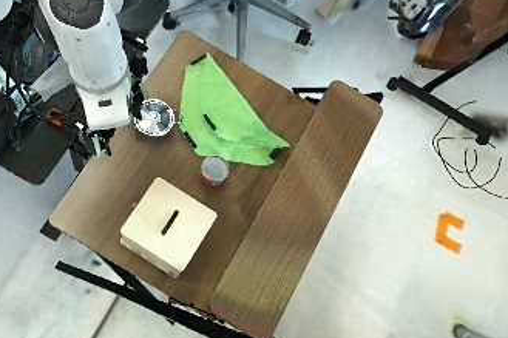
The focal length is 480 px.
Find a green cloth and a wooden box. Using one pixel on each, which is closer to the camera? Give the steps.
Green cloth: pixel (243, 136), depth ~ 119.6 cm
Wooden box: pixel (184, 226), depth ~ 100.6 cm
Depths: 100.6 < 119.6
Answer: wooden box
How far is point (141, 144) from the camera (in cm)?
116.1
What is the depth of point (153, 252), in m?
0.98
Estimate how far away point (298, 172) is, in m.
1.06
